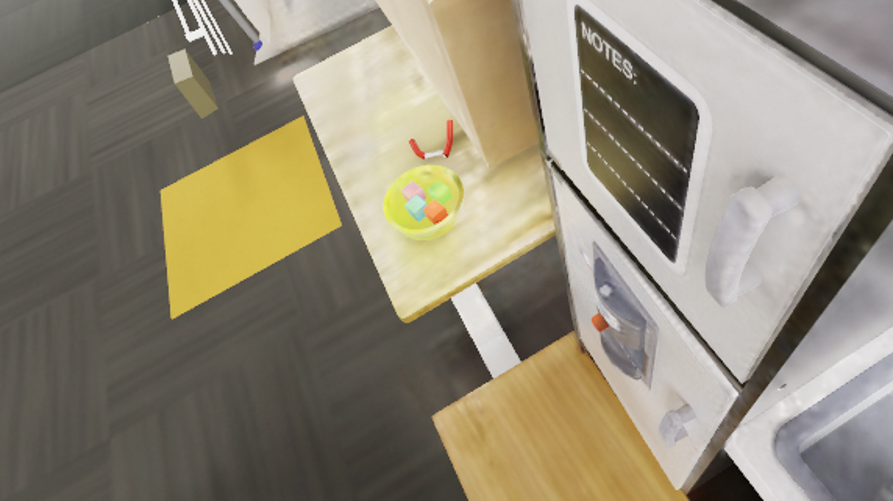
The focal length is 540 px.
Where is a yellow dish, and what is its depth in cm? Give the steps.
Pixel: (428, 174)
Edges: (384, 202), (463, 202)
Apparent size = 463 - 384 = 79 px
Physical size ≈ 12.8 cm
Depth = focal length * physical size / apparent size = 540 * 12.8 / 79 = 87.5 cm
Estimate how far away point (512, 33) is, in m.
0.710
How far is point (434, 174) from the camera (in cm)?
87.1
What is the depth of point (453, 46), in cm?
68.3
